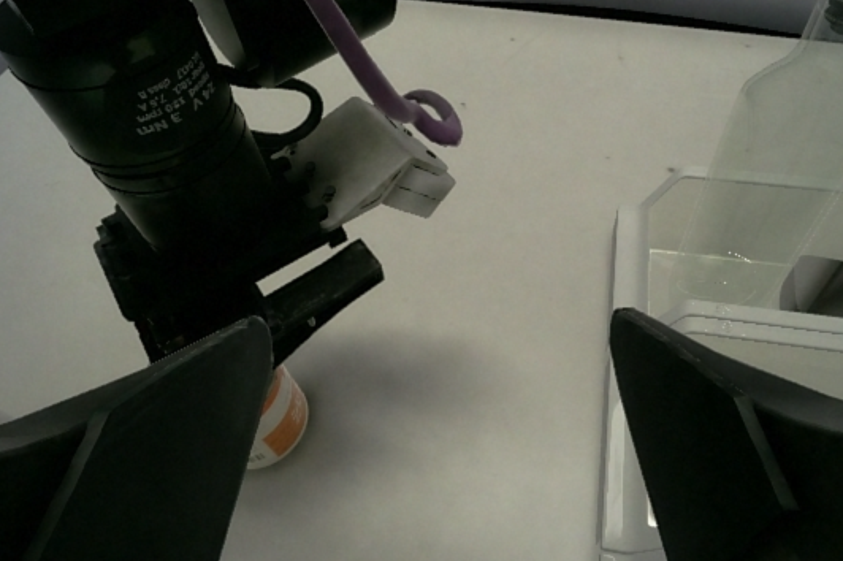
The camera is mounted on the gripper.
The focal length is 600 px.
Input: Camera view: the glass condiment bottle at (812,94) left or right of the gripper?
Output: Right for the glass condiment bottle at (812,94).
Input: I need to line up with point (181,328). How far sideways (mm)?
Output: Close to 109 mm left.
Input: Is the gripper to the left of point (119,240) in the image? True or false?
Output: false
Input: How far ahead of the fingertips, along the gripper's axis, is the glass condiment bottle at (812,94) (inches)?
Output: Roughly 5.2 in ahead of the tips.
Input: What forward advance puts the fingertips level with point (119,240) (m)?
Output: Close to 0.100 m.
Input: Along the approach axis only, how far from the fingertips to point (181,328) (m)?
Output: Something like 0.054 m.
